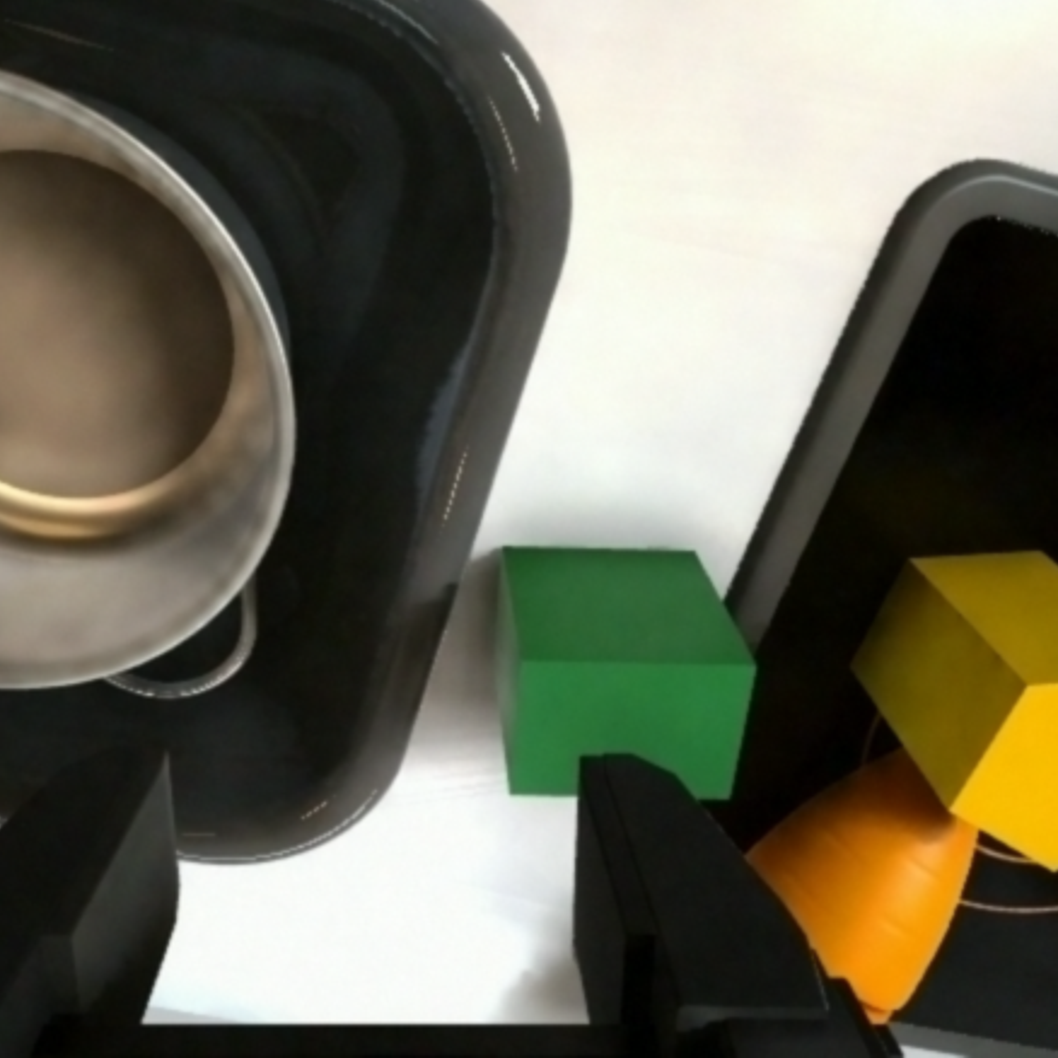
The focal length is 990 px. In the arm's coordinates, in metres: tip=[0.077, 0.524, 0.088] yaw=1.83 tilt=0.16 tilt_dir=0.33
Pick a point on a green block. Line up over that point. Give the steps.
Green block: pixel (588, 617)
Where the gripper would land: (390, 546)
Error right in the image ~ 0.034 m
Error up in the image ~ 0.004 m
Image right, in the arm's axes = (cos(yaw), sin(yaw)) = (cos(1.83), sin(1.83)) = (-0.256, 0.967)
Image up, in the arm's axes = (-sin(yaw), cos(yaw)) = (-0.967, -0.256)
Move = error right * image right + error up * image up = 0.034 * (-0.256, 0.967) + 0.004 * (-0.967, -0.256) = (-0.013, 0.032) m
Target = tip + move = (0.077, 0.524) + (-0.013, 0.032) = (0.064, 0.556) m
Distance to move = sqrt((-0.013)**2 + 0.032**2) = 0.035 m
Lined up before the move (within 0.02 m)? 0.035 >= 0.02, so no
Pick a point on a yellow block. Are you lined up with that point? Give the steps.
Yellow block: pixel (972, 655)
Where the gripper would land: (390, 546)
Error right in the image ~ 0.096 m
Error up in the image ~ 0.000 m
Image right, in the arm's axes = (cos(yaw), sin(yaw)) = (cos(1.83), sin(1.83)) = (-0.256, 0.967)
Image up, in the arm's axes = (-sin(yaw), cos(yaw)) = (-0.967, -0.256)
Move = error right * image right + error up * image up = 0.096 * (-0.256, 0.967) + 0.000 * (-0.967, -0.256) = (-0.025, 0.093) m
Target = tip + move = (0.077, 0.524) + (-0.025, 0.093) = (0.052, 0.617) m
Distance to move = sqrt((-0.025)**2 + 0.093**2) = 0.096 m
Lined up (within 0.02 m)? 0.096 >= 0.02, so no
